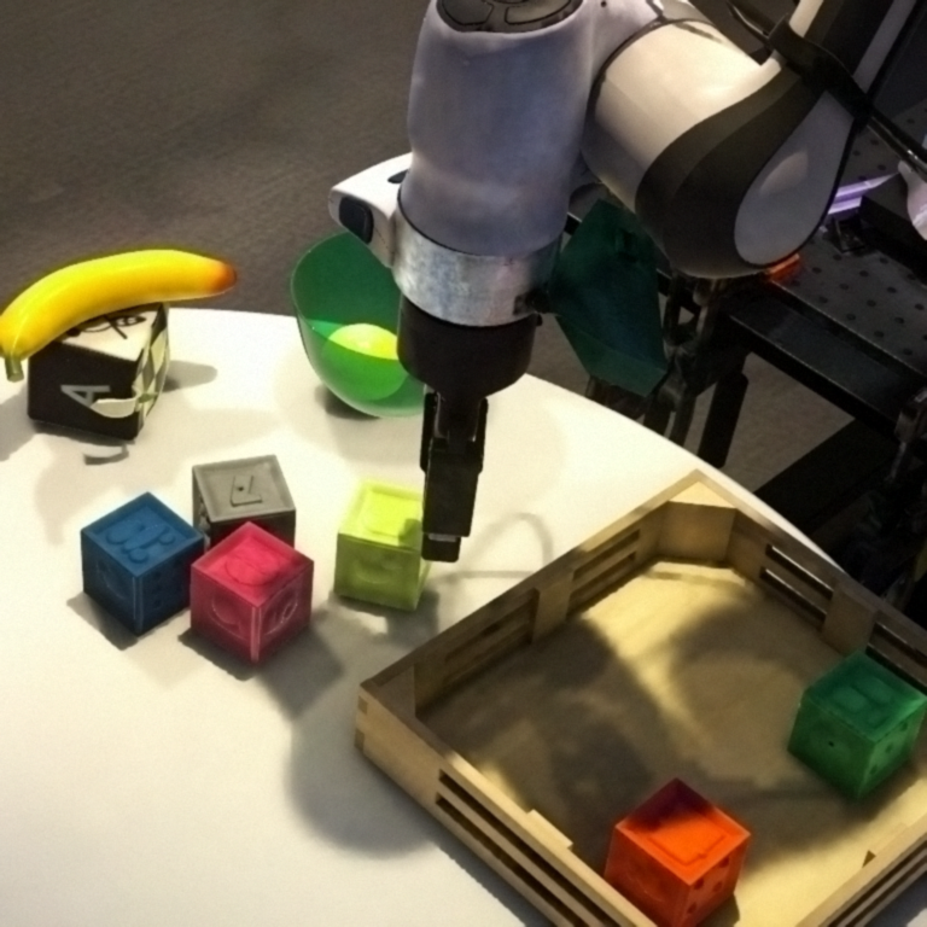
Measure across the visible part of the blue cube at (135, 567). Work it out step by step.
Actual span ≈ 7.5 cm
Edge pixels: (101, 607), (179, 516)
Span in pixels = √((179 - 101)² + (607 - 516)²) = 120 px
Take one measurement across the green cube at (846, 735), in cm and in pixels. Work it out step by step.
Actual span ≈ 7.4 cm
Edge pixels: (818, 773), (894, 674)
Span in pixels = √((894 - 818)² + (773 - 674)²) = 125 px
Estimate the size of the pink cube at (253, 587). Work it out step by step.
Actual span ≈ 7.4 cm
Edge pixels: (218, 643), (283, 542)
Span in pixels = √((283 - 218)² + (643 - 542)²) = 120 px
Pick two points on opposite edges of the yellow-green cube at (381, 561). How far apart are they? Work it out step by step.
Actual span ≈ 7.5 cm
Edge pixels: (373, 602), (398, 486)
Span in pixels = √((398 - 373)² + (602 - 486)²) = 119 px
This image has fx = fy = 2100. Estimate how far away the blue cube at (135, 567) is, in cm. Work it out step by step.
Distance from the camera = focal length · actual span / span in pixels = 2100 · 7.5 / 120 = 131.2 cm
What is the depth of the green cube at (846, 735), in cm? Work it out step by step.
Distance from the camera = focal length · actual span / span in pixels = 2100 · 7.4 / 125 = 124.3 cm
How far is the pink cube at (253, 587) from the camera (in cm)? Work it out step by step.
Distance from the camera = focal length · actual span / span in pixels = 2100 · 7.4 / 120 = 129.5 cm
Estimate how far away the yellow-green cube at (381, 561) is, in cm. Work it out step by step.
Distance from the camera = focal length · actual span / span in pixels = 2100 · 7.5 / 119 = 132.4 cm
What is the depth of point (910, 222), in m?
1.553
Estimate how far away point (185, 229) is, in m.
2.840
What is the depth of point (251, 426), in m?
1.446
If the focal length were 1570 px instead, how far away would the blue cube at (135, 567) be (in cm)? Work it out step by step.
Distance from the camera = focal length · actual span / span in pixels = 1570 · 7.5 / 120 = 98.1 cm
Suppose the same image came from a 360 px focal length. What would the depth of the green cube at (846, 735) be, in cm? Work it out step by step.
Distance from the camera = focal length · actual span / span in pixels = 360 · 7.4 / 125 = 21.3 cm
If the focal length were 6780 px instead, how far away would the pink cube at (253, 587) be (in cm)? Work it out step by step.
Distance from the camera = focal length · actual span / span in pixels = 6780 · 7.4 / 120 = 418.1 cm
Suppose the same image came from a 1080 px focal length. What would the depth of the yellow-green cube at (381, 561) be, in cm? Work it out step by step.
Distance from the camera = focal length · actual span / span in pixels = 1080 · 7.5 / 119 = 68.1 cm
